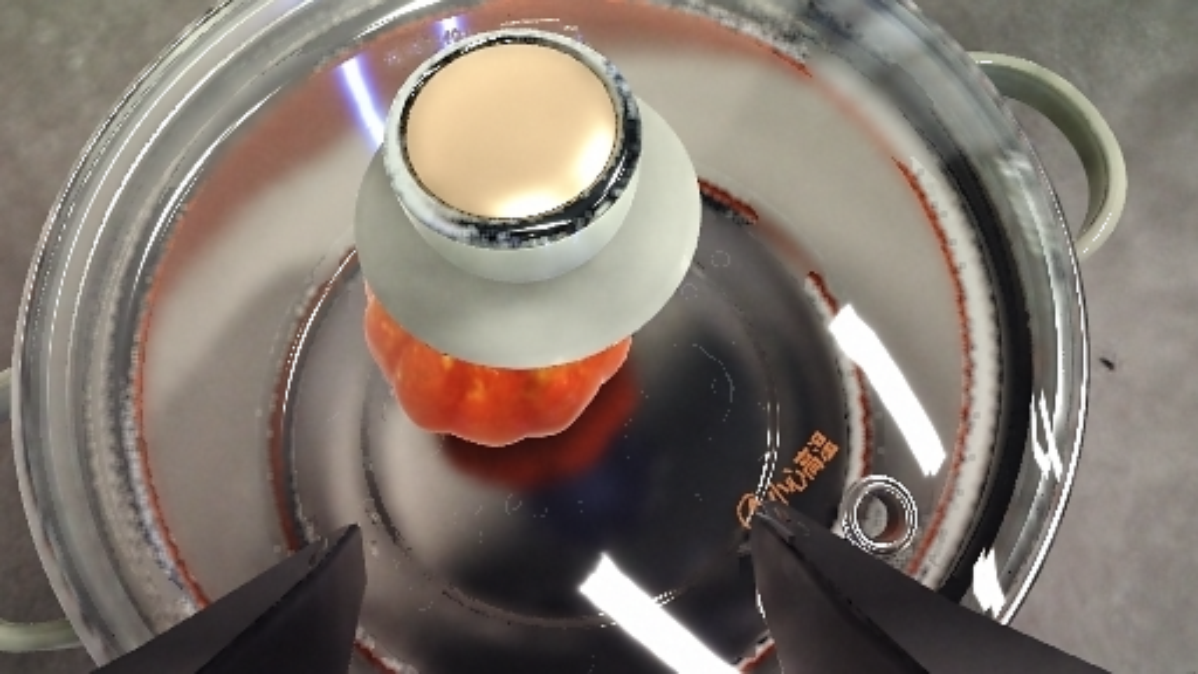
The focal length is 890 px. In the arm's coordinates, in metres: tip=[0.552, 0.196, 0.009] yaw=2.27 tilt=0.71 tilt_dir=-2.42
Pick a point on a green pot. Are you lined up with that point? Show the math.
Green pot: at (1049, 90)
Where the gripper would land, going straight down: (575, 585)
Offset right in the image ≈ 0.130 m
Offset up in the image ≈ 0.126 m
Image right, in the arm's axes = (cos(yaw), sin(yaw)) = (cos(2.27), sin(2.27)) = (-0.644, 0.765)
Image up, in the arm's axes = (-sin(yaw), cos(yaw)) = (-0.765, -0.644)
Move = offset right × image right + offset up × image up = 0.130 × (-0.644, 0.765) + 0.126 × (-0.765, -0.644) = (-0.180, 0.018) m
New position = tip + move = (0.552, 0.196) + (-0.180, 0.018) = (0.372, 0.214) m
Length of the move = √((-0.180)² + 0.018²) = 0.181 m
Lined up (within 0.02 m)? 0.181 ≥ 0.02, so no
